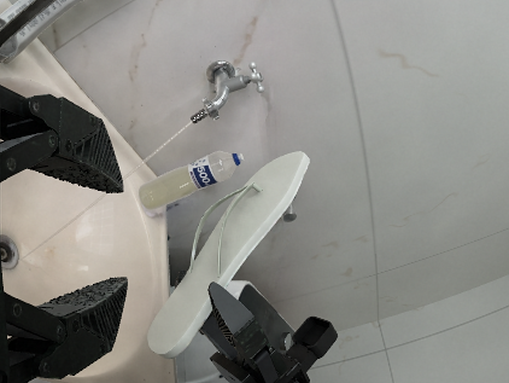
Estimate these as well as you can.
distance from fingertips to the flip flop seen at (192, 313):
14.6 cm.
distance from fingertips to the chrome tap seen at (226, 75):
42.6 cm.
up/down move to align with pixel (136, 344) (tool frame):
Down by 17.8 cm.
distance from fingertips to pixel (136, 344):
36.9 cm.
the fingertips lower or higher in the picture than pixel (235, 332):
Higher.
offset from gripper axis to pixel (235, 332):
Right by 6.0 cm, then down by 8.9 cm.
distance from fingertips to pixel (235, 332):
15.3 cm.
